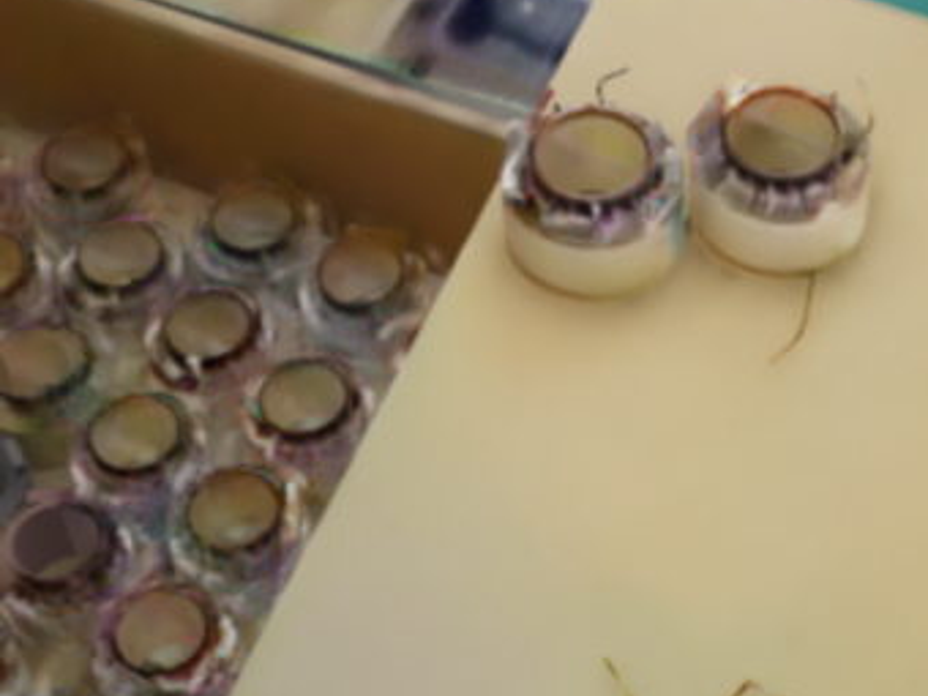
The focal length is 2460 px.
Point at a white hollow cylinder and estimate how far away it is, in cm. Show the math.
Location: (803, 126)
Opposite edges: (687, 215), (865, 223)
Span in the image = √((865 - 687)² + (223 - 215)²) = 178 px
Physical span ≈ 5.5 cm
Depth = focal length × physical span / span in the image = 2460 × 5.5 / 178 = 76.0 cm
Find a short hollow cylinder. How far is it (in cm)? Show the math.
Location: (236, 320)
Opposite edges: (147, 307), (255, 379)
Span in the image = √((255 - 147)² + (379 - 307)²) = 130 px
Physical span ≈ 5.6 cm
Depth = focal length × physical span / span in the image = 2460 × 5.6 / 130 = 106.0 cm
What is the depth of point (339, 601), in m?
0.686
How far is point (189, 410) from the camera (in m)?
1.013
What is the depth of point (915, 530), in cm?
70.3
